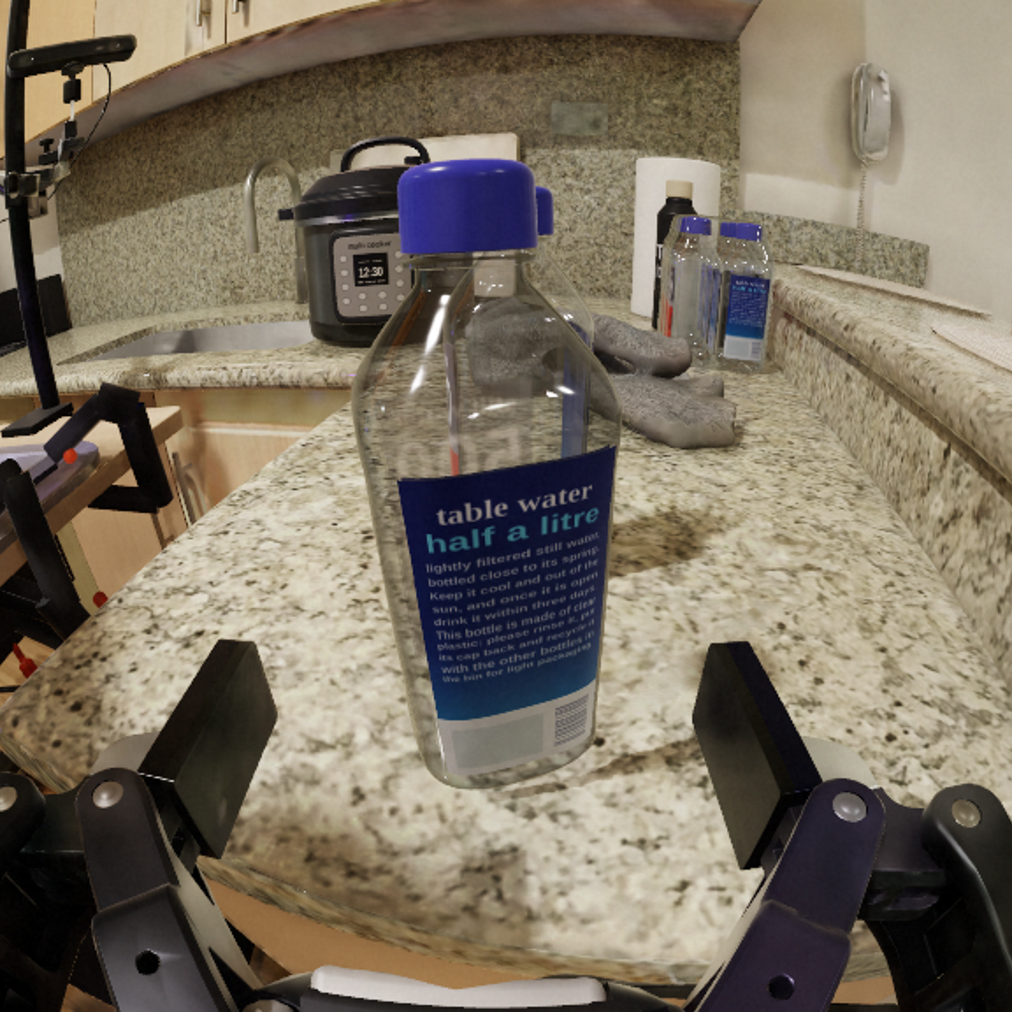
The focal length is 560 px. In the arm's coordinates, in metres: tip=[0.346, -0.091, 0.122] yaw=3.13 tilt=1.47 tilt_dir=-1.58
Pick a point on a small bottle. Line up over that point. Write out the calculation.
Small bottle: pixel (527, 564)
Where the gripper would land: (492, 835)
Error right in the image ~ 0.010 m
Error up in the image ~ 0.017 m
Image right, in the arm's axes = (cos(yaw), sin(yaw)) = (cos(3.13), sin(3.13)) = (-1.000, 0.012)
Image up, in the arm's axes = (-sin(yaw), cos(yaw)) = (-0.012, -1.000)
Move = error right * image right + error up * image up = 0.010 * (-1.000, 0.012) + 0.017 * (-0.012, -1.000) = (-0.010, -0.017) m
Goal = tip + move = (0.346, -0.091) + (-0.010, -0.017) = (0.336, -0.108) m
Distance to move = sqrt((-0.010)**2 + (-0.017)**2) = 0.01972 m
Lined up before moving (within 0.02 m)? 0.01972 < 0.02, so yes
